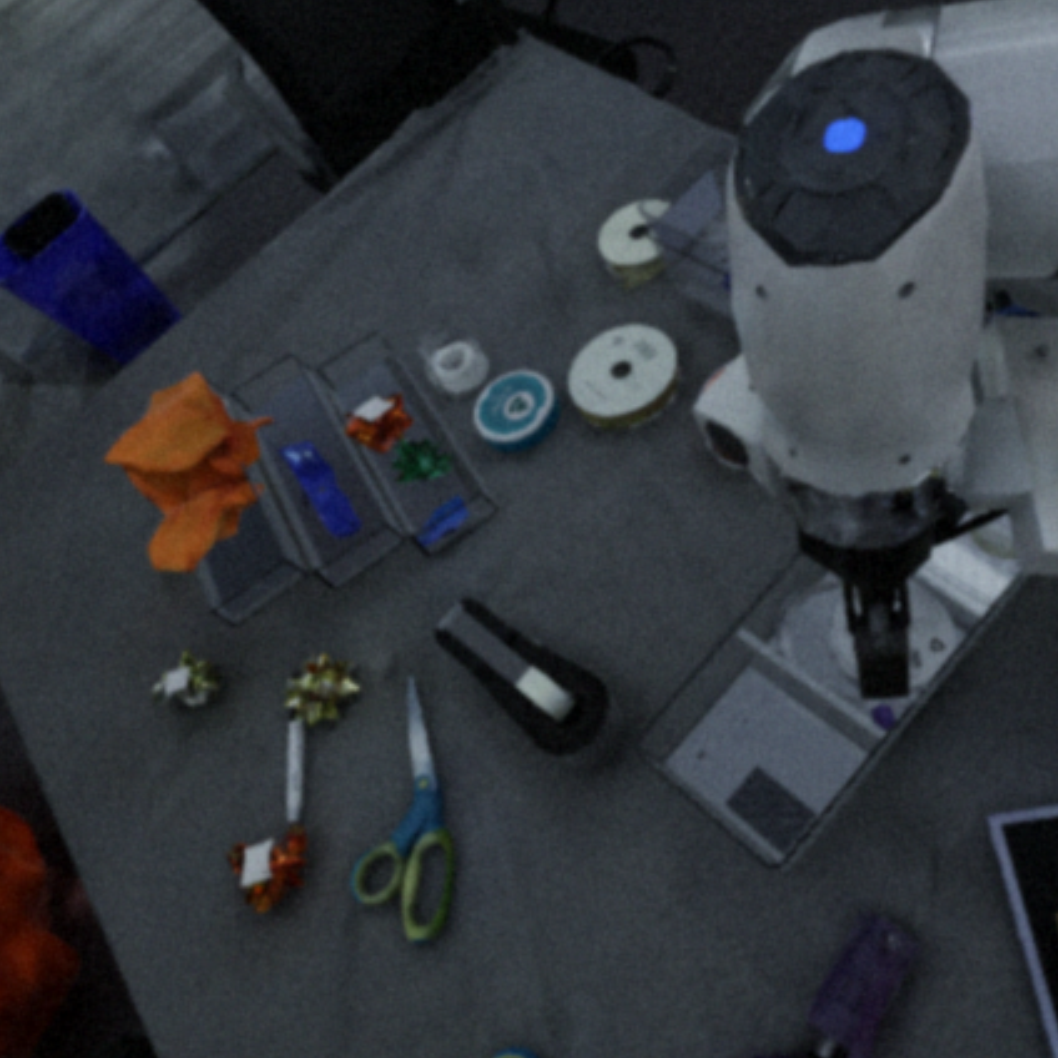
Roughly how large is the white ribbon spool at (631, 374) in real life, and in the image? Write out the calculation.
Physical size ≈ 9.7 cm
Edges: (576, 402), (675, 353)
Size in pixels = √((675 - 576)² + (402 - 353)²) = 110 px
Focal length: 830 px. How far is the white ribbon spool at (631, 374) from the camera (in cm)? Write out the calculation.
Depth = focal length · physical size / size in pixels = 830 · 9.7 / 110 = 73.2 cm
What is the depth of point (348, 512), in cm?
71.8
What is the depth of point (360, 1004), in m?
0.599
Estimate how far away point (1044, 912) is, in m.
0.494
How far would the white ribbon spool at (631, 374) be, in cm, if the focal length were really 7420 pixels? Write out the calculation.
Depth = focal length · physical size / size in pixels = 7420 · 9.7 / 110 = 654.3 cm
